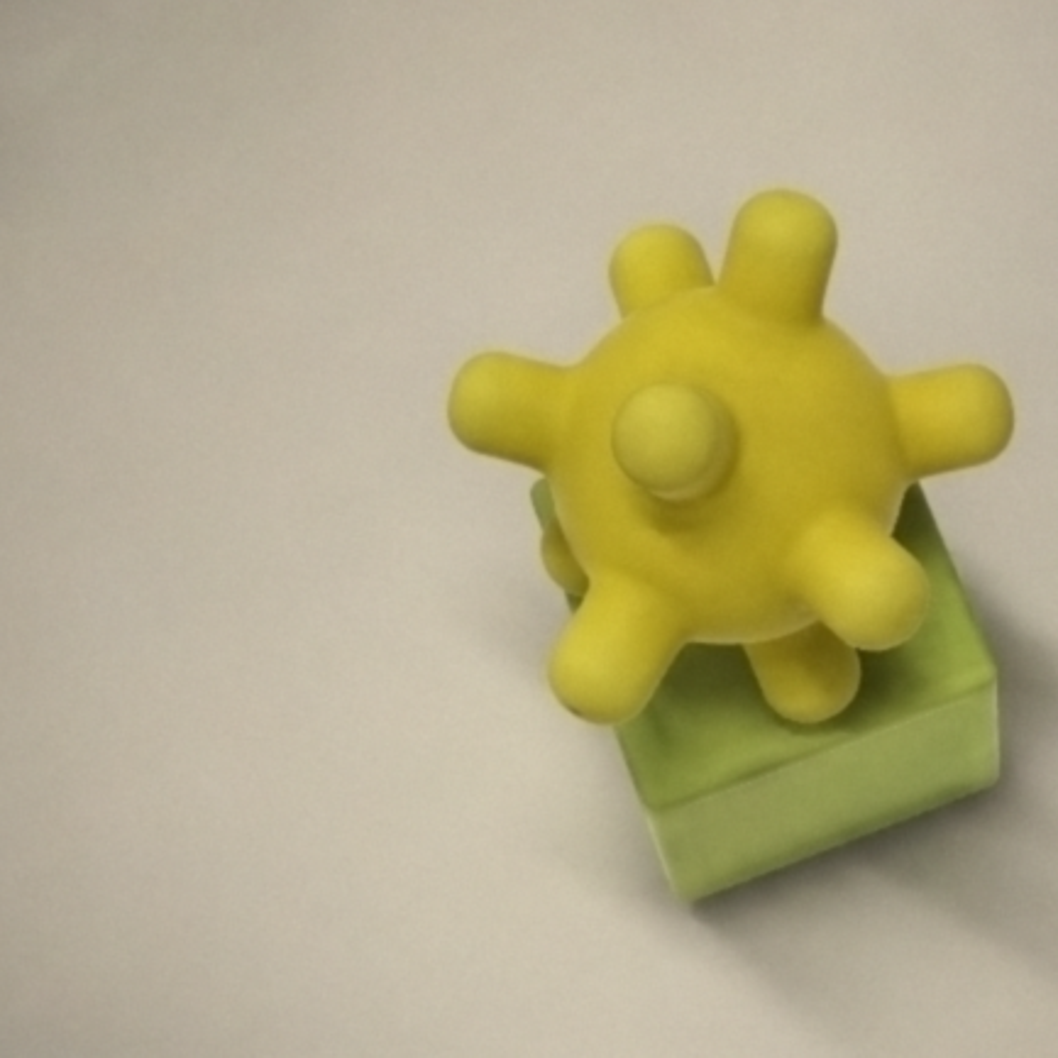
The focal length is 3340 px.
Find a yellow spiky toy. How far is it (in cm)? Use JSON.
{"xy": [734, 441], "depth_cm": 43.3}
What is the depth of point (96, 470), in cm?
55.9
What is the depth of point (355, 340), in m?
0.566
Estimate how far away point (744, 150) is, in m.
0.575
